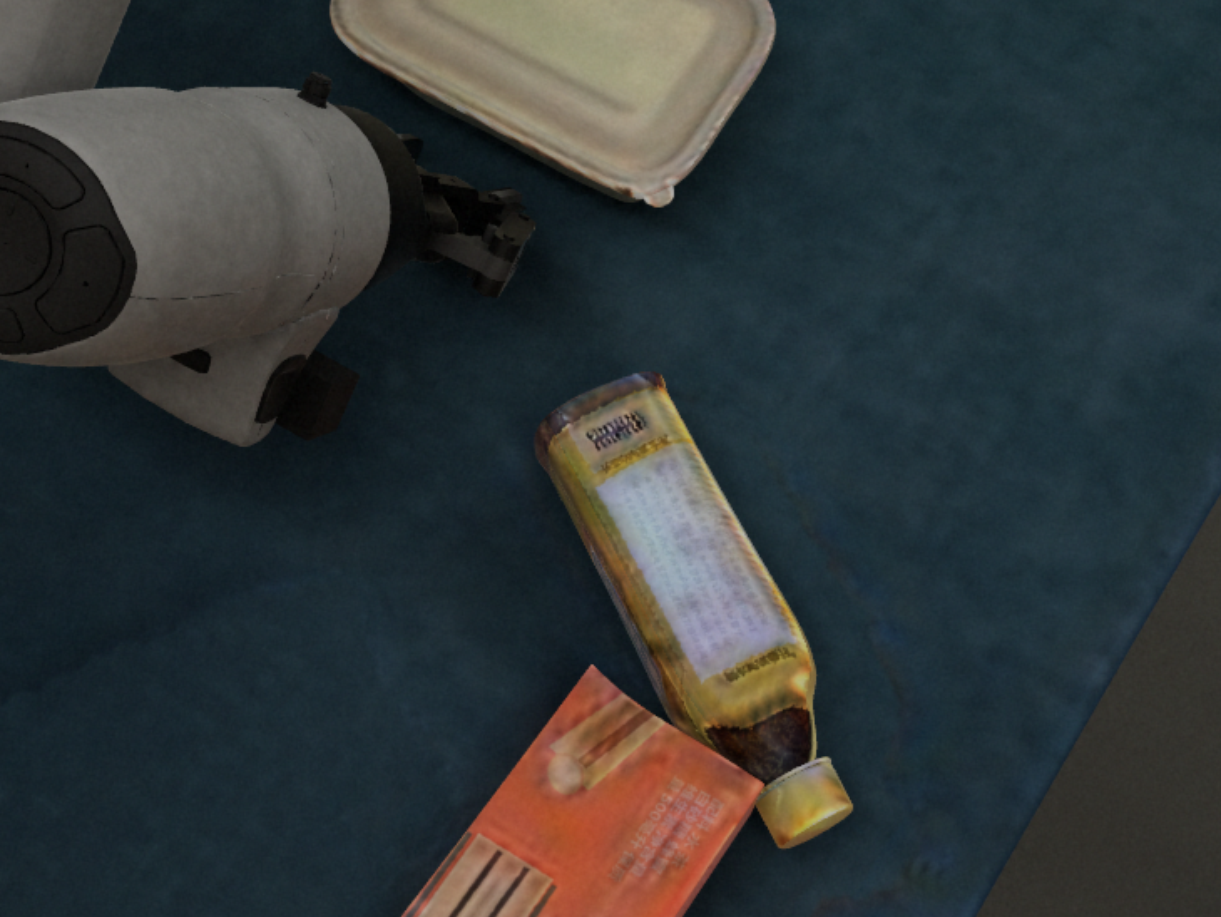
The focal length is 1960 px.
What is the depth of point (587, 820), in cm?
76.3
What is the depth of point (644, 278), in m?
0.915
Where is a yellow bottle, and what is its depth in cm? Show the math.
Position in the image: (611, 445)
Opposite edges: (620, 617), (754, 549)
Span in pixels = sqrt((754 - 620)^2 + (617 - 549)^2) = 150 px
Physical span ≈ 6.3 cm
Distance = focal length * physical span / span in pixels = 1960 * 6.3 / 150 = 82.3 cm
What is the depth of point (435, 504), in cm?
86.1
